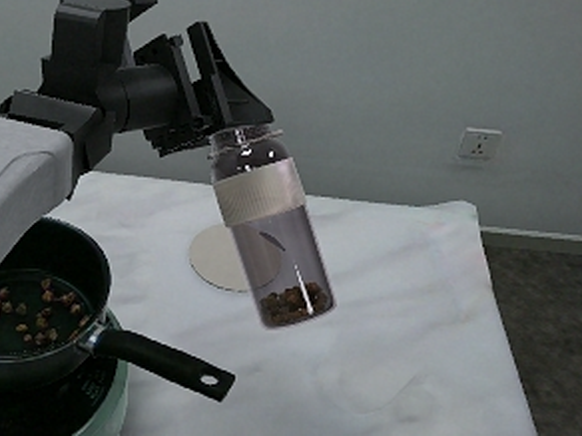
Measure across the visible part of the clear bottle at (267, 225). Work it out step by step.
Physical size ≈ 7.7 cm
Edges: (231, 238), (308, 212)
Size in the image = √((308 - 231)² + (238 - 212)²) = 81 px
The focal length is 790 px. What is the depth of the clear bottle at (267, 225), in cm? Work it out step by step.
Distance from the camera = focal length × physical size / size in the image = 790 × 7.7 / 81 = 75.1 cm
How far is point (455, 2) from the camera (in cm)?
178.5
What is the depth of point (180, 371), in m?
0.710
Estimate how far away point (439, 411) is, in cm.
89.7
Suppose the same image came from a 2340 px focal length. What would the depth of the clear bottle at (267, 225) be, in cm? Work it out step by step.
Distance from the camera = focal length × physical size / size in the image = 2340 × 7.7 / 81 = 222.4 cm
